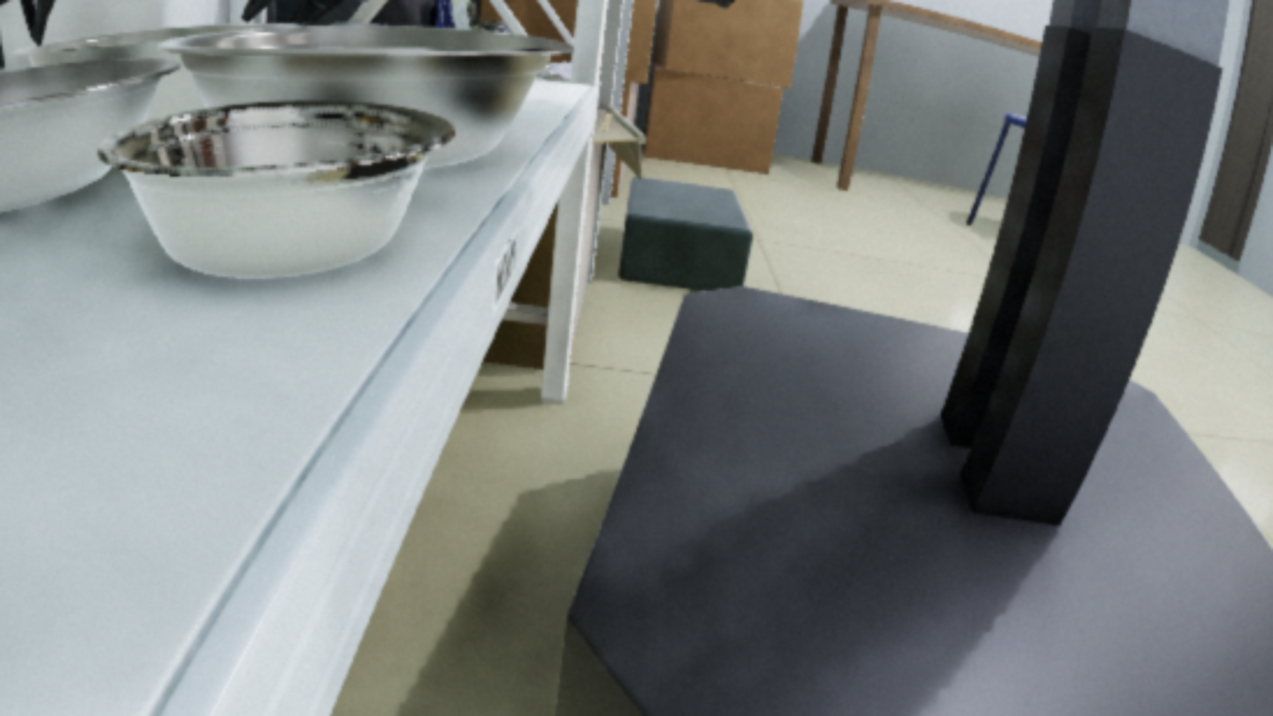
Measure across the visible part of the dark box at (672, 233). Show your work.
Physical size ~ 25.7 cm
Endpoints: (625, 227), (752, 244)
Size in the image = sqrt((752 - 625)**2 + (244 - 227)**2) = 128 px
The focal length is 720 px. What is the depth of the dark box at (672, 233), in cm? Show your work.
Distance from the camera = focal length * physical size / size in the image = 720 * 25.7 / 128 = 144.6 cm
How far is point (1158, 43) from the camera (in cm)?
31.6
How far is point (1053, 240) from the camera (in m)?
0.412
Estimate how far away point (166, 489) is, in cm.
12.6
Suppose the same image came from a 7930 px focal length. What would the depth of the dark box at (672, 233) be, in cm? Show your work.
Distance from the camera = focal length * physical size / size in the image = 7930 * 25.7 / 128 = 1592.2 cm
